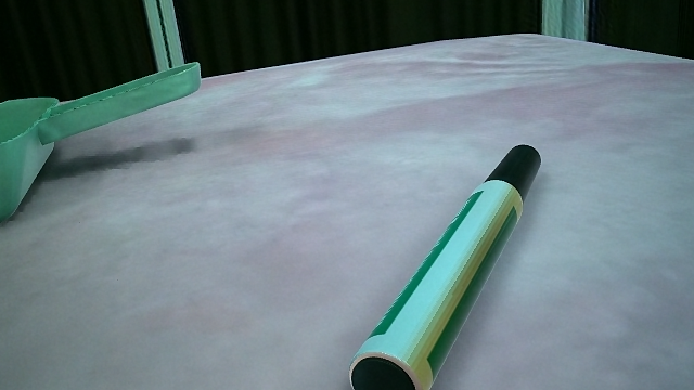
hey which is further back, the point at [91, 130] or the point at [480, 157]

The point at [91, 130]

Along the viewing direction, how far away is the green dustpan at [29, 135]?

266 millimeters

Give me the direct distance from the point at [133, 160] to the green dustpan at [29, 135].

61 millimeters

